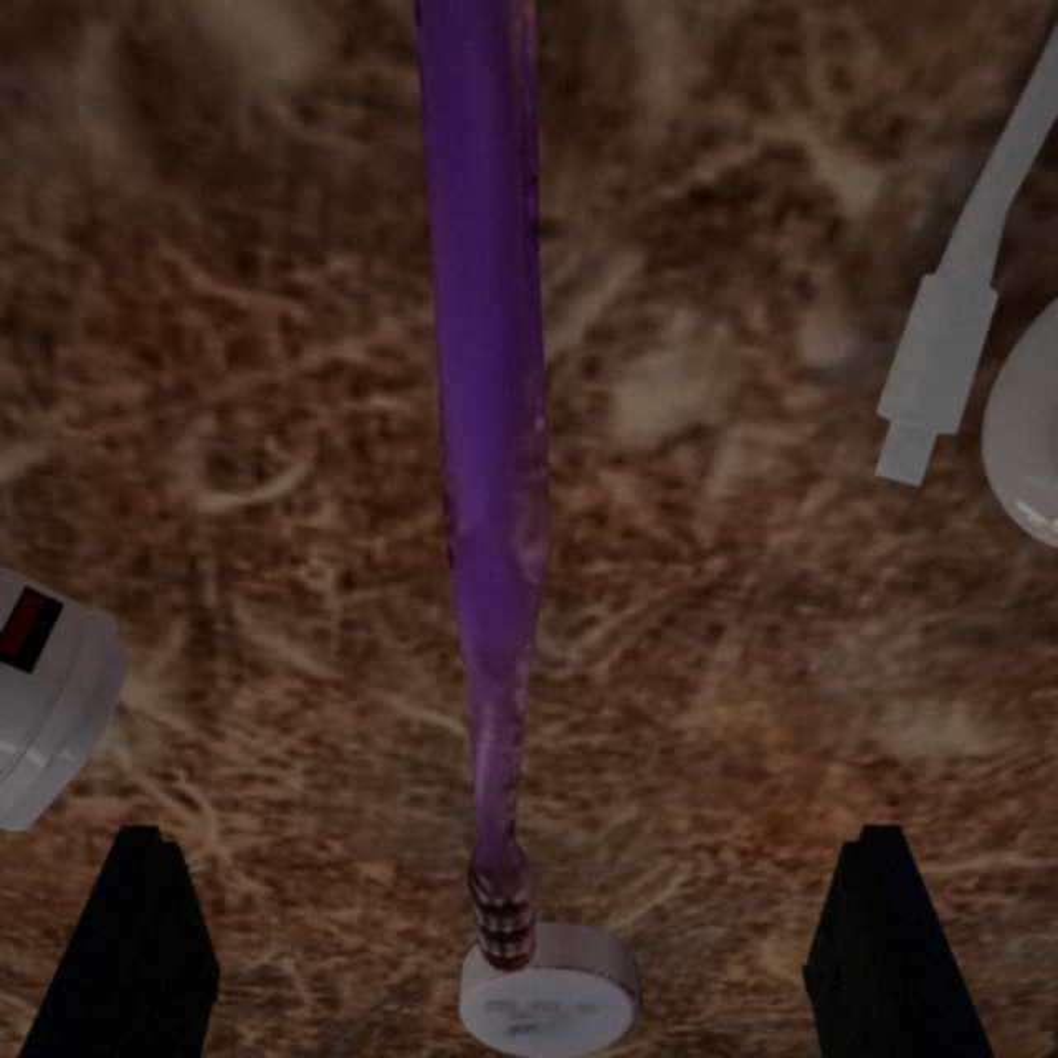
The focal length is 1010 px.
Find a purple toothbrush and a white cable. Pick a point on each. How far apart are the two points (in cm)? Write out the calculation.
Purple toothbrush: at (496, 390), depth ≈ 12.6 cm
White cable: at (916, 407), depth ≈ 11.7 cm
Offset in the image plane ≈ 4.9 cm
Depth offset = 12.6 − 11.7 = 0.9 cm
Total distance = √(offset in the image plane² + depth offset²) = √(4.9² + 0.9²) = 5.0 cm
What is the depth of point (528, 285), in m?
0.12
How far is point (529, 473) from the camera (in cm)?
13.4
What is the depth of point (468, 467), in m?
0.13
